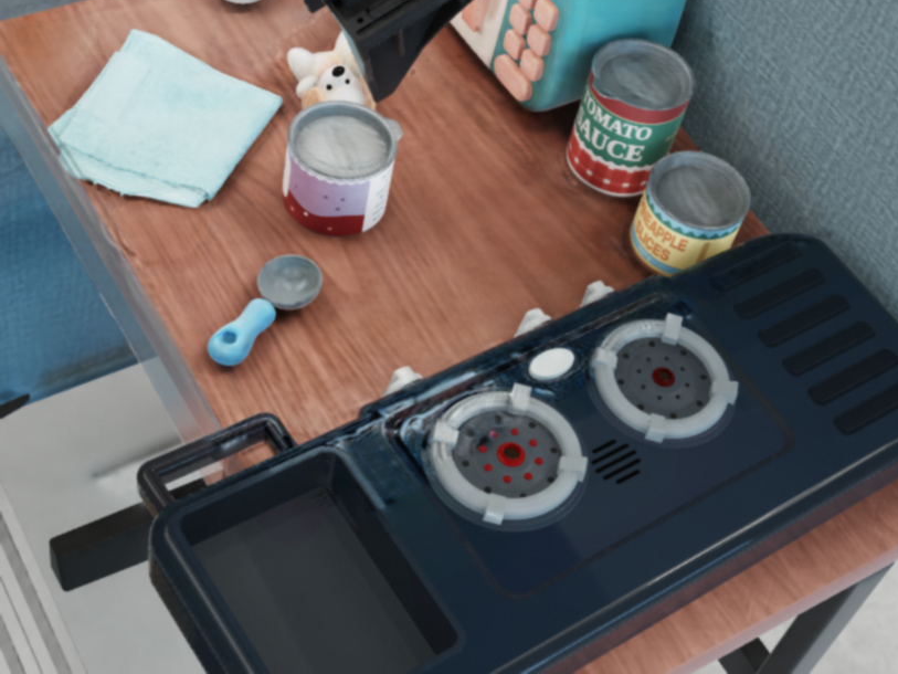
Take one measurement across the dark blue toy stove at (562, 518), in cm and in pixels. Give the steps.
Actual span ≈ 18.4 cm
Endpoints: (501, 343), (609, 650)
Span in pixels = √((609 - 501)² + (650 - 343)²) = 325 px
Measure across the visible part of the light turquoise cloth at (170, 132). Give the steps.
Actual span ≈ 10.6 cm
Endpoints: (85, 91), (236, 165)
Span in pixels = √((236 - 85)² + (165 - 91)²) = 168 px
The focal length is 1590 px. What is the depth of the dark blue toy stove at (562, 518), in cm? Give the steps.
Distance from the camera = focal length · actual span / span in pixels = 1590 · 18.4 / 325 = 90.0 cm
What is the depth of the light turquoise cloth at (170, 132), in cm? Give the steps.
Distance from the camera = focal length · actual span / span in pixels = 1590 · 10.6 / 168 = 100.3 cm
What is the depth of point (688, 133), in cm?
111.4
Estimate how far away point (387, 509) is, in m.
0.819
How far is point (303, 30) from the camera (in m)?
1.081
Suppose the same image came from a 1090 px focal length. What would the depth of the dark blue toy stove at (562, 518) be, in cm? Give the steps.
Distance from the camera = focal length · actual span / span in pixels = 1090 · 18.4 / 325 = 61.7 cm
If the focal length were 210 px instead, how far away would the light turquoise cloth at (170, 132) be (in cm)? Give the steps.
Distance from the camera = focal length · actual span / span in pixels = 210 · 10.6 / 168 = 13.2 cm
